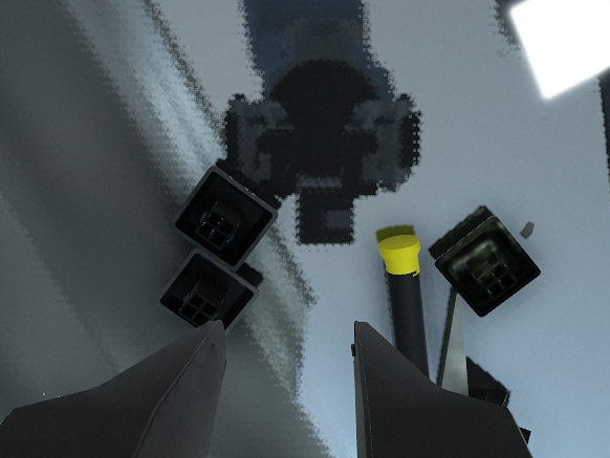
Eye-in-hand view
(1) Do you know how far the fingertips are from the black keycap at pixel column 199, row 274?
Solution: That's about 2.1 inches.
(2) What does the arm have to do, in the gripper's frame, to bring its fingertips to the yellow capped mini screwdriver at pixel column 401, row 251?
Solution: Looks like 0.8 inches to the right, 0.0 inches up and 1.6 inches forward.
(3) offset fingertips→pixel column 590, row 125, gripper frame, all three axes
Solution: To get to pixel column 590, row 125: 2.3 inches to the right, 1.0 inches up and 2.0 inches forward.
